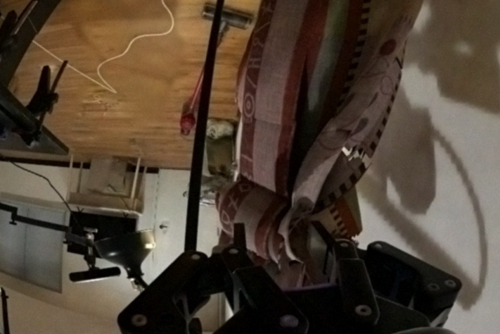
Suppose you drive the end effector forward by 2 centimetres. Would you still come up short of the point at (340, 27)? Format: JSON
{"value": false}
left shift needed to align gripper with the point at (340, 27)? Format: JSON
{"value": false}
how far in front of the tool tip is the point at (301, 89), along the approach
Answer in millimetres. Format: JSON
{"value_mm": 24}
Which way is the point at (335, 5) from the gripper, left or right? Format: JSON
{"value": "right"}
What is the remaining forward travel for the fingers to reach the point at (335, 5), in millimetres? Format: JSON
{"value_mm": 11}
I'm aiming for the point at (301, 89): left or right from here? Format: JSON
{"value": "right"}
